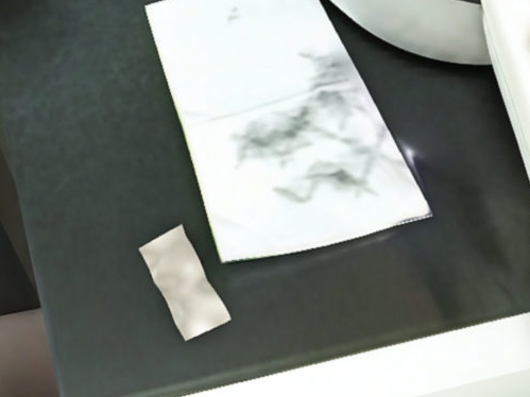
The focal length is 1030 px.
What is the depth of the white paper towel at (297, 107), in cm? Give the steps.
Actual size ≈ 10.5 cm
Opposite edges: (186, 141), (366, 87)
Size in pixels = √((366 - 186)² + (141 - 87)²) = 188 px
Depth = focal length × actual size / size in pixels = 1030 × 10.5 / 188 = 57.5 cm
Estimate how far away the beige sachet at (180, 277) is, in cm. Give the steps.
Actual size ≈ 5.8 cm
Opposite edges: (158, 236), (208, 330)
Size in pixels = √((208 - 158)² + (330 - 236)²) = 106 px
Depth = focal length × actual size / size in pixels = 1030 × 5.8 / 106 = 56.4 cm
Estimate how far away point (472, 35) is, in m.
0.494
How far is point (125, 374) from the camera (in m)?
0.535
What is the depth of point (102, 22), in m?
0.597
